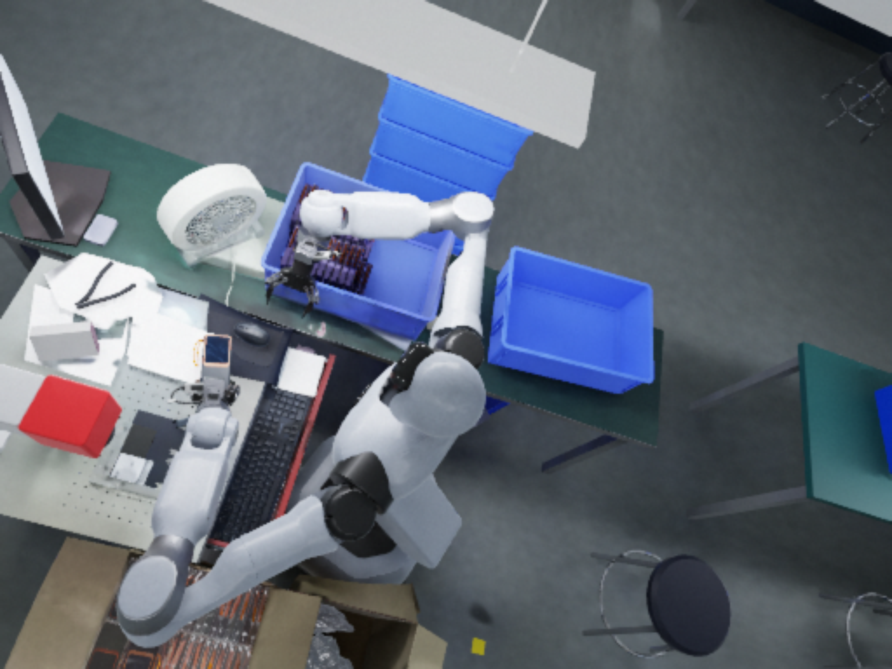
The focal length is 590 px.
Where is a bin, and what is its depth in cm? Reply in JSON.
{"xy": [612, 321], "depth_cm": 204.5}
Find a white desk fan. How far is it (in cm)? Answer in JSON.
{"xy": [183, 213], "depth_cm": 150.2}
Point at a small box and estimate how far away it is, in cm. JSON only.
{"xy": [81, 340], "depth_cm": 145.3}
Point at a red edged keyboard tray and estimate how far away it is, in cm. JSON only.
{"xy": [281, 507], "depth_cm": 153.3}
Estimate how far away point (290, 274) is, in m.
1.425
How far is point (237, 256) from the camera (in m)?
1.761
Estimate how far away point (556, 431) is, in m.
2.655
